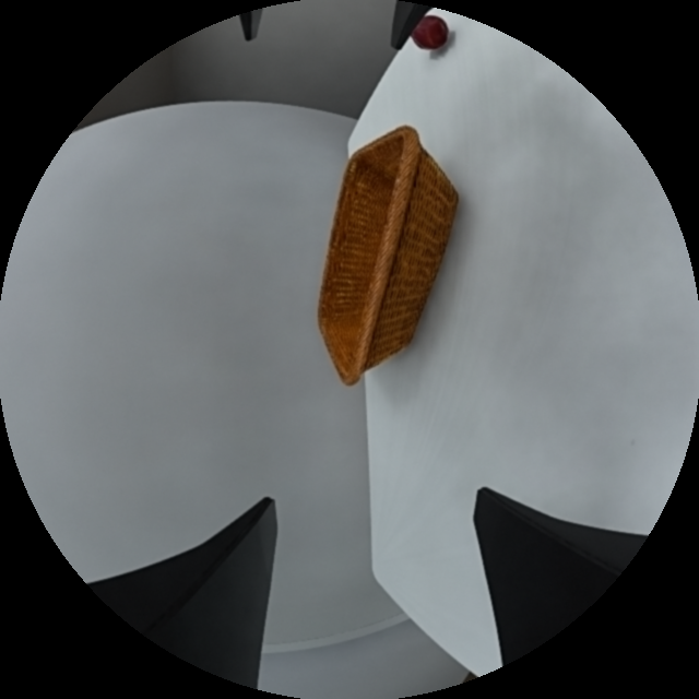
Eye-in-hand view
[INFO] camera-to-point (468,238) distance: 217 mm
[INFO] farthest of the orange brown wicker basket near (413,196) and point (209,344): Point (209,344)
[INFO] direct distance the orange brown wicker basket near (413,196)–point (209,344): 400 mm
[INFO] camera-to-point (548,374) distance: 140 mm
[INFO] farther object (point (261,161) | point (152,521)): Point (261,161)
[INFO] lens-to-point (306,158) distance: 555 mm
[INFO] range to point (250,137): 506 mm
